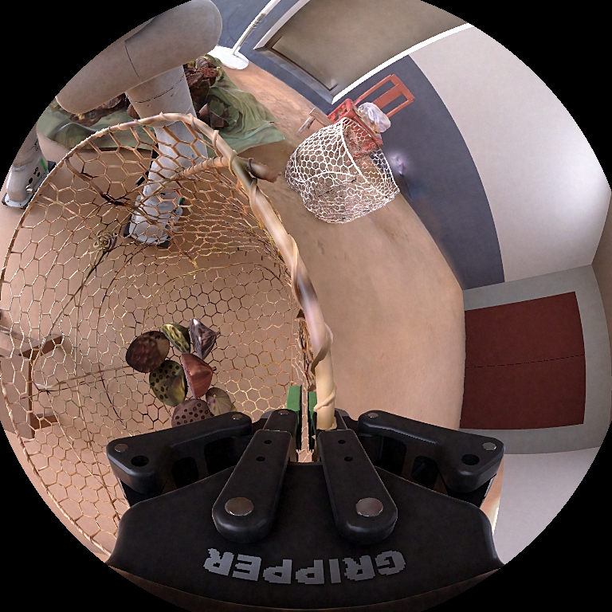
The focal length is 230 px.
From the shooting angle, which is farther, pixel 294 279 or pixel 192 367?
pixel 192 367

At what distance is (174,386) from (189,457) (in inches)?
18.79

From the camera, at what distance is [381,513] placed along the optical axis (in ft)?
0.089

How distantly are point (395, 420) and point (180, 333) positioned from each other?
18.09 inches

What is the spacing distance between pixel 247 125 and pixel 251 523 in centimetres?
127.1

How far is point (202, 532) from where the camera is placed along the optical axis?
25mm

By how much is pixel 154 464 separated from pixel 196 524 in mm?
24

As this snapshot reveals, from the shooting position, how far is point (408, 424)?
0.069 metres

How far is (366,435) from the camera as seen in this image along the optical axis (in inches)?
2.95

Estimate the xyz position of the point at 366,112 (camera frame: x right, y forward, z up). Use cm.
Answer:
(43.2, 115.7, 138.8)

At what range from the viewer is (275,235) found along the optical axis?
8.6 cm

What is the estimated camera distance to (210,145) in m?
0.128

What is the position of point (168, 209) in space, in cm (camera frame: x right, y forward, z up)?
(-42.8, 56.7, 29.9)

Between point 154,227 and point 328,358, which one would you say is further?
point 154,227

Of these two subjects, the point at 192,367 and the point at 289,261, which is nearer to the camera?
the point at 289,261

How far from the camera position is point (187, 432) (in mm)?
63

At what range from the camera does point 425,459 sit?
0.065m

